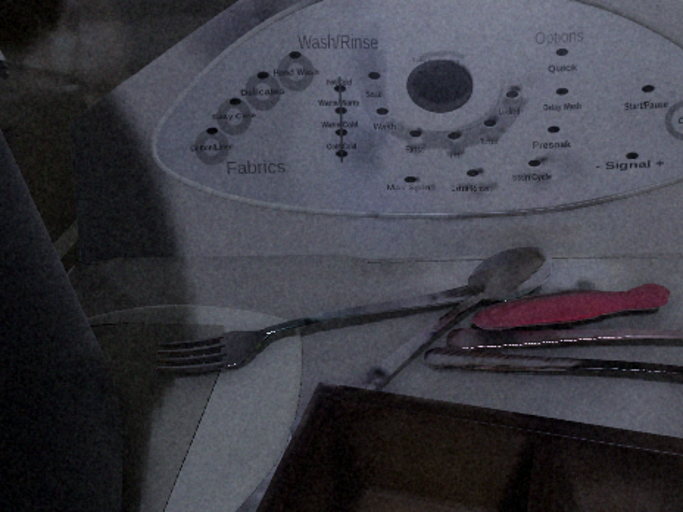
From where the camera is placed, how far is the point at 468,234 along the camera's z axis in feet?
1.153

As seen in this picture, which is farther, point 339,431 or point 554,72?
point 554,72

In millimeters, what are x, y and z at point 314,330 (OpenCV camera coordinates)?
(-12, 38, 306)

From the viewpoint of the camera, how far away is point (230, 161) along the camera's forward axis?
369 mm

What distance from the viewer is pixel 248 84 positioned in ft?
1.187

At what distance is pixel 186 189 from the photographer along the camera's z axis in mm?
377

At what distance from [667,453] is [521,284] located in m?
0.158

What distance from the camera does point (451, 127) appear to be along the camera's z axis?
0.345 metres

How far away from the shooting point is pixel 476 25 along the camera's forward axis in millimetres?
336

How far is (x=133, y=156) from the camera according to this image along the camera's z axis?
381 millimetres

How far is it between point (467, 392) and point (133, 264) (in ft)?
0.750

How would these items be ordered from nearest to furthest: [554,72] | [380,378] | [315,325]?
[380,378] → [315,325] → [554,72]

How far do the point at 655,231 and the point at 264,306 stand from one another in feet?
0.759

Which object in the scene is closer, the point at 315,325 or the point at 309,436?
the point at 309,436

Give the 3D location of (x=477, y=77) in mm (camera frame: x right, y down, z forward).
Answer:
(82, -105, 339)

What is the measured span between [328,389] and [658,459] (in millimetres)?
103

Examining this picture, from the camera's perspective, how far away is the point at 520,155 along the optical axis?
1.117 ft

